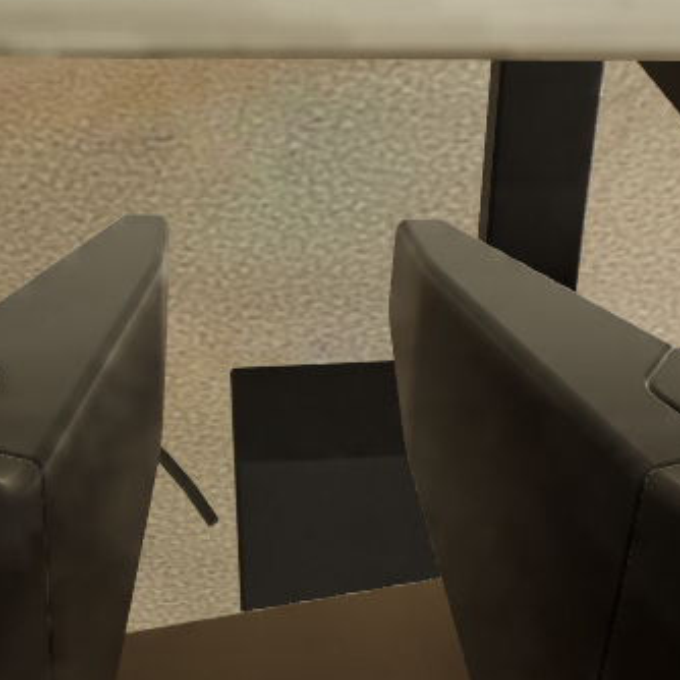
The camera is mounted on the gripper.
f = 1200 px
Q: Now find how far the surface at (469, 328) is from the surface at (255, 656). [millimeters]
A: Approximately 60 millimeters.
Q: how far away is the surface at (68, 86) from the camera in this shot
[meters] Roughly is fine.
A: Approximately 0.88 meters.
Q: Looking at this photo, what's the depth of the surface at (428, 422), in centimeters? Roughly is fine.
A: Approximately 10 centimeters.
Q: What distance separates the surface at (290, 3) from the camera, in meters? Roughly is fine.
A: Approximately 0.07 meters.
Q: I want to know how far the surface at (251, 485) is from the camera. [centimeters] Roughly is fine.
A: Approximately 78 centimeters.
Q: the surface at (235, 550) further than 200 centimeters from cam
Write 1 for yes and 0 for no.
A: 0
